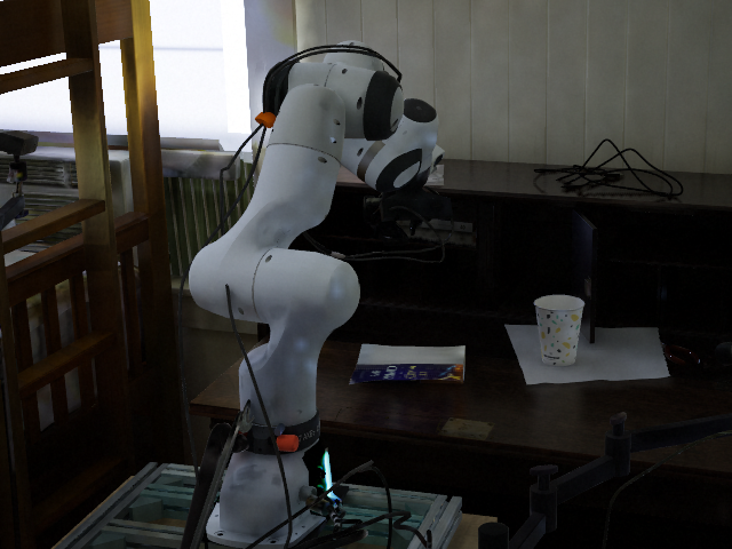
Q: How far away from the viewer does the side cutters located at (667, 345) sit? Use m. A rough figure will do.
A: About 2.5 meters
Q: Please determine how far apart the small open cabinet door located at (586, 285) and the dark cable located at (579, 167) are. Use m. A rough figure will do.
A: About 0.3 meters
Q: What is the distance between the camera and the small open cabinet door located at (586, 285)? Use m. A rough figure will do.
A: About 2.5 meters
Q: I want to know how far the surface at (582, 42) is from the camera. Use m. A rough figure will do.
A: About 2.8 meters
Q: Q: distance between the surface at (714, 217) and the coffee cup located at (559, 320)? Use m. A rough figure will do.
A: About 0.6 meters
